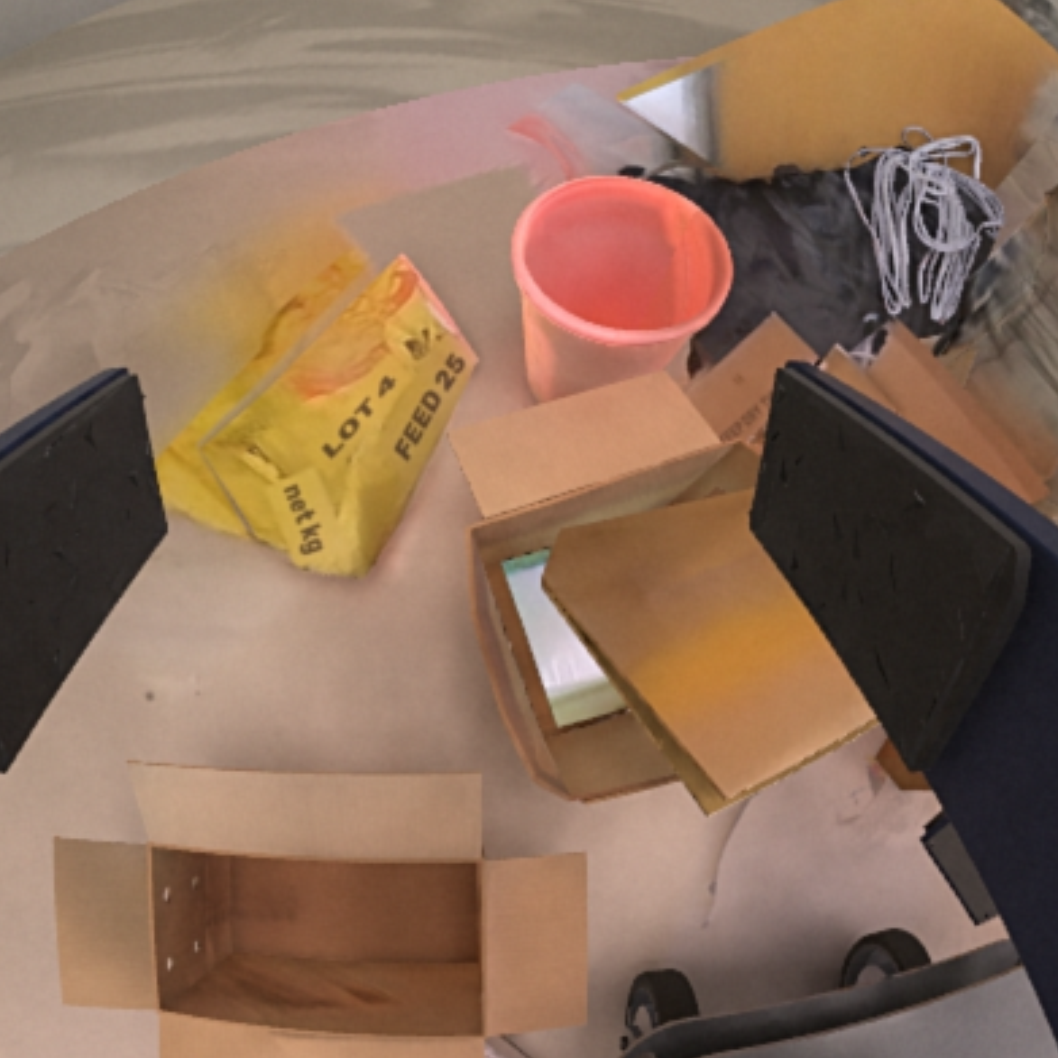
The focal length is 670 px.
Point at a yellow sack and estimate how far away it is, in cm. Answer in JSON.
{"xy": [347, 447], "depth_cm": 89.8}
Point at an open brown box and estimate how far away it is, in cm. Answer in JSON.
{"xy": [320, 956], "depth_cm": 71.1}
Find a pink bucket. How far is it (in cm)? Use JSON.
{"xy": [588, 290], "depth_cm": 92.7}
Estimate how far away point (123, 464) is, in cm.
8.2
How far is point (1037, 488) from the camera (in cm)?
73.6
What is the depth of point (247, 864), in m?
0.753
